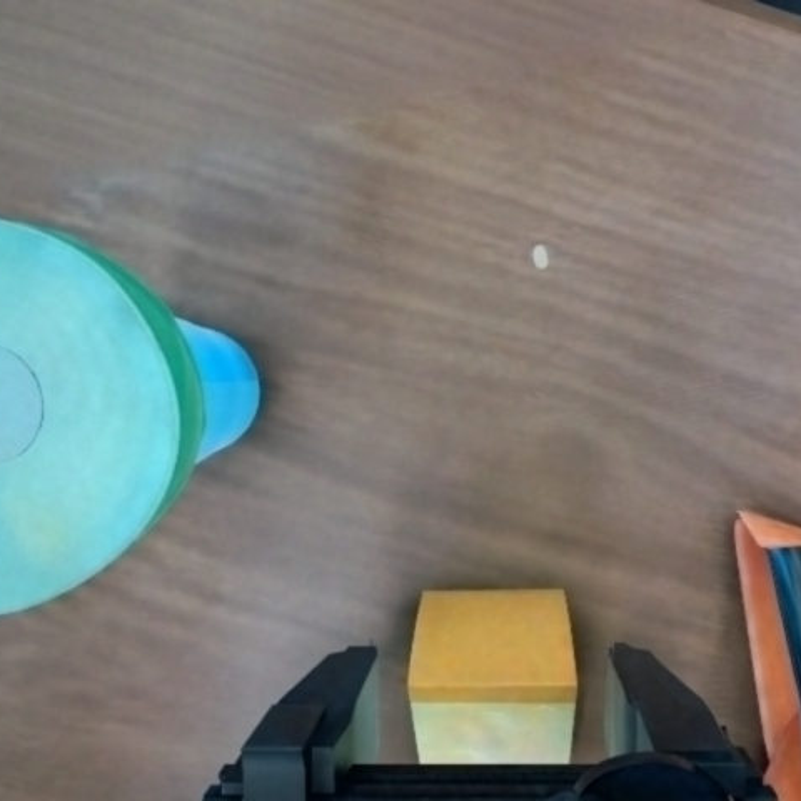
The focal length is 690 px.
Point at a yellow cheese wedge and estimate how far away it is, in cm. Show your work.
Location: (504, 683)
Opposite edges: (408, 676), (577, 676)
Apparent size = 577 - 408 = 169 px
Physical size: about 3.7 cm
Distance from the camera = focal length * physical size / apparent size = 690 * 3.7 / 169 = 15.1 cm
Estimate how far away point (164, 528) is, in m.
0.183
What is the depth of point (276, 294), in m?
0.179
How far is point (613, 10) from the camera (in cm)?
17.4
